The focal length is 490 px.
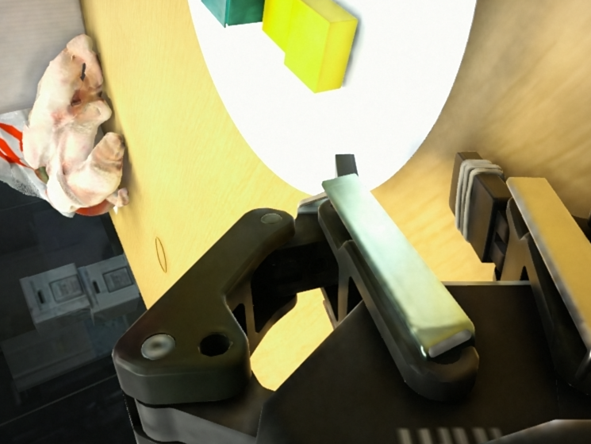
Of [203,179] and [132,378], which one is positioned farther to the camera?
[203,179]

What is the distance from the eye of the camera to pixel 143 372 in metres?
0.081

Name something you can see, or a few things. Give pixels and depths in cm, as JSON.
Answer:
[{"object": "yellow block", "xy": [317, 69], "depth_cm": 20.8}]

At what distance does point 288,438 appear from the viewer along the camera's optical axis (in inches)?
2.83

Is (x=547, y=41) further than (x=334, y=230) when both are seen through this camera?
Yes

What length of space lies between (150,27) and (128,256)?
0.568 meters

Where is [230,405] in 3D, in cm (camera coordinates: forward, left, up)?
(8.5, 1.1, -3.2)

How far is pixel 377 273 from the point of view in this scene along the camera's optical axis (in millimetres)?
91

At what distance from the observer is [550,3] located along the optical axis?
5.41 inches

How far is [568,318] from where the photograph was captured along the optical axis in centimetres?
8.3

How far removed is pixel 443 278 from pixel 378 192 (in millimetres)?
49

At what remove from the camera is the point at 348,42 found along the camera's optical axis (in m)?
0.205

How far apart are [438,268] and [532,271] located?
111 millimetres

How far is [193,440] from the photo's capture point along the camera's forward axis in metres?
0.087

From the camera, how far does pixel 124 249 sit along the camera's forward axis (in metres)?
0.926

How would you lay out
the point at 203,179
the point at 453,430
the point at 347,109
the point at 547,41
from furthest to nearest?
1. the point at 203,179
2. the point at 347,109
3. the point at 547,41
4. the point at 453,430

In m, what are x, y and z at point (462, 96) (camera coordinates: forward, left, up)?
(0.171, -0.059, 0.044)

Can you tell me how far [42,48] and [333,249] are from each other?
64.6 cm
